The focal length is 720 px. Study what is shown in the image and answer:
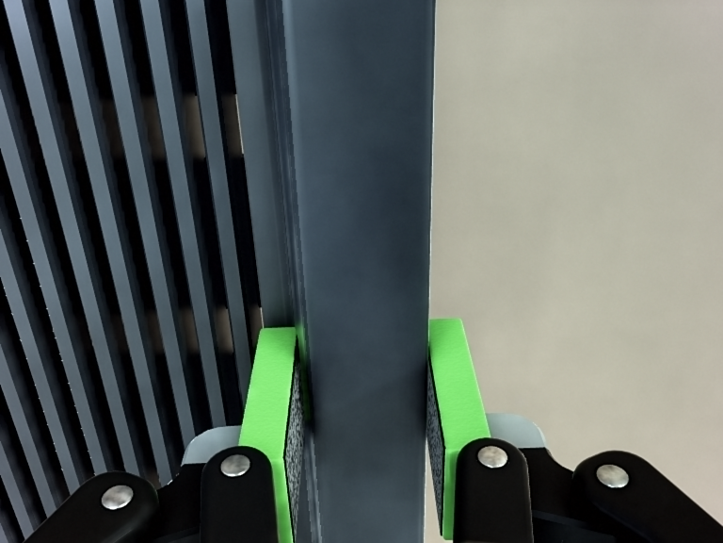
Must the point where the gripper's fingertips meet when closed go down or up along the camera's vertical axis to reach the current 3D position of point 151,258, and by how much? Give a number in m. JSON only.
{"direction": "up", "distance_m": 0.024}

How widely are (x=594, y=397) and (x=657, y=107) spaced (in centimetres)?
10.5

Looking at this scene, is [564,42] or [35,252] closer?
[35,252]

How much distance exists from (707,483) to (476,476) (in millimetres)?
205

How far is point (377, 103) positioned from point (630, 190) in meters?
0.125

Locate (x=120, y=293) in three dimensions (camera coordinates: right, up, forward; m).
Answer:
(-0.053, -0.005, 0.159)

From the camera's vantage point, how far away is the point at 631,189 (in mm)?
217

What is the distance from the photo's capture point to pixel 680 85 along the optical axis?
0.201 meters

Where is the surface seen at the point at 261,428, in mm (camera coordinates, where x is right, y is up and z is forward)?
(-18, -29, 132)

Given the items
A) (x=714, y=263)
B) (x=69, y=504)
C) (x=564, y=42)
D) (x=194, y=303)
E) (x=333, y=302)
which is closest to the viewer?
(x=69, y=504)

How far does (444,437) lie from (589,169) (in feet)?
0.386

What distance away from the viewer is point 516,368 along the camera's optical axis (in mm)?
250

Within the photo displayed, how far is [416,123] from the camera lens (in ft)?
0.400

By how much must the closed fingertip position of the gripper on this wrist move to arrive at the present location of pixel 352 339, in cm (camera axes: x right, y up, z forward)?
(-0.2, 0.8, -2.2)

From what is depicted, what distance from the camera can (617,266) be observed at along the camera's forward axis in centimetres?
23.0

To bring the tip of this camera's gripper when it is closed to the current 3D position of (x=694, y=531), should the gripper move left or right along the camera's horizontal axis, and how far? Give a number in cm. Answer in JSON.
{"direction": "right", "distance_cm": 4.9}

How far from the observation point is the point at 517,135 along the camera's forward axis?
0.208m

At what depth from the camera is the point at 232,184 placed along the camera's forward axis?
148 millimetres

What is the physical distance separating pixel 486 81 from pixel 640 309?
0.314ft

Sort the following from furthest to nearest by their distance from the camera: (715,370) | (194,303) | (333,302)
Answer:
(715,370), (194,303), (333,302)

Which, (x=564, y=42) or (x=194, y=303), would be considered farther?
(x=564, y=42)

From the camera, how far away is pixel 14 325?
17.0 cm

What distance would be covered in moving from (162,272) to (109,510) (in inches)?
2.26

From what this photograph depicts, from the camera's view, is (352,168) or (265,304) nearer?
(352,168)

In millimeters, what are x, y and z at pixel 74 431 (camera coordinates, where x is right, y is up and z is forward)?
(-73, -41, 184)

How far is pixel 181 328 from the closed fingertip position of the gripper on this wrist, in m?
0.043

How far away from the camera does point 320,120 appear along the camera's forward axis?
12.2 cm
